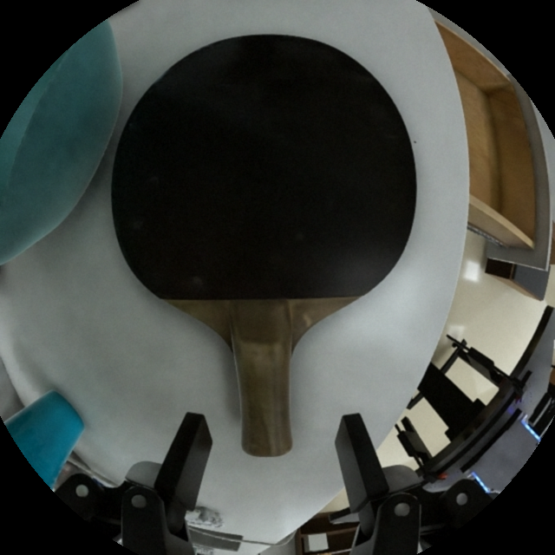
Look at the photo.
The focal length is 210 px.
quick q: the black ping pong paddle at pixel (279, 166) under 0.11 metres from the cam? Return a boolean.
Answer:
true
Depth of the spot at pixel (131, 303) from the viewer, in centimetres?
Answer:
about 10.3 centimetres
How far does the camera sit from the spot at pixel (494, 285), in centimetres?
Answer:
about 101.7 centimetres
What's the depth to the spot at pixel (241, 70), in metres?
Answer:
about 0.070 metres
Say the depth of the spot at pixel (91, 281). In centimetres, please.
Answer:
about 10.0 centimetres
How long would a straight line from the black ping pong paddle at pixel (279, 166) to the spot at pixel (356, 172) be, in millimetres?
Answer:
about 33 millimetres
